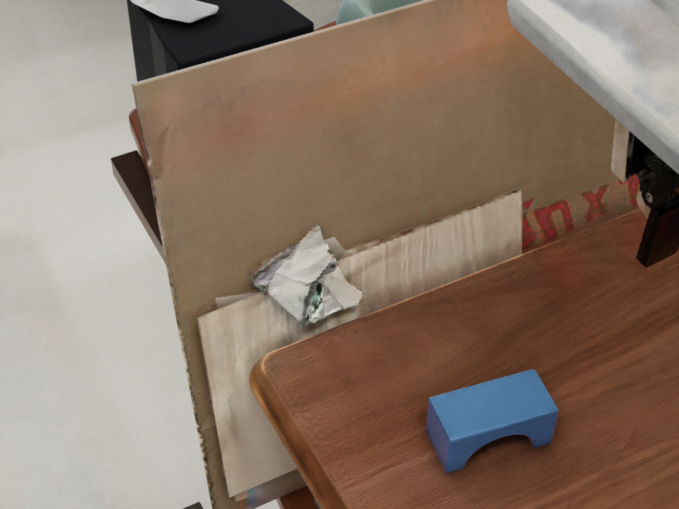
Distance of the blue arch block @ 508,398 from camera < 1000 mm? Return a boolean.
True

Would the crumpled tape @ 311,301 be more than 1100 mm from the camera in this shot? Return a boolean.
False

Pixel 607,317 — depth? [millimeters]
703 mm.

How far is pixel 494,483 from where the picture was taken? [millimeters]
623 mm.

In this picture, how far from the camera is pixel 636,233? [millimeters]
751 mm.

